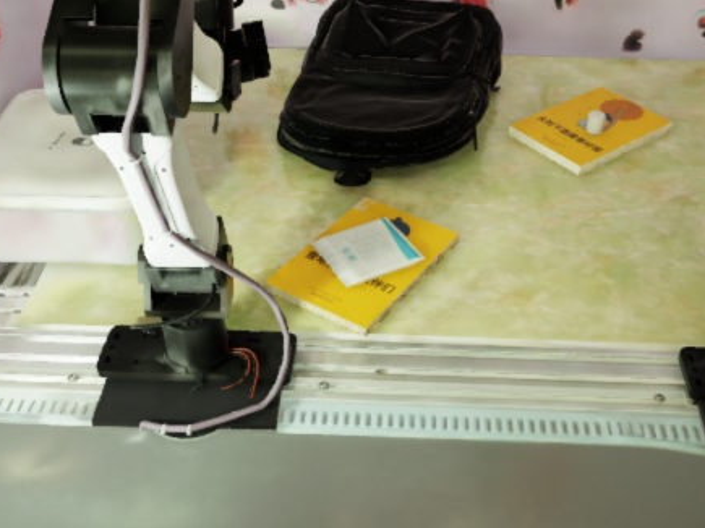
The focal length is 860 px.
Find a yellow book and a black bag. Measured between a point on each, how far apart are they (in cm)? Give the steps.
Yellow book: at (551, 133), depth: about 126.1 cm
Black bag: at (358, 107), depth: about 120.3 cm
Offset in the image plane: about 28.0 cm
Depth offset = 126.1 - 120.3 = 5.8 cm
Total distance = sqrt(offset in the image plane^2 + depth offset^2) = sqrt(28.0^2 + 5.8^2) = 28.6 cm
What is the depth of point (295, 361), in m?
0.92
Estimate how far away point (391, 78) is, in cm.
126.5
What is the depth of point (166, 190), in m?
0.70
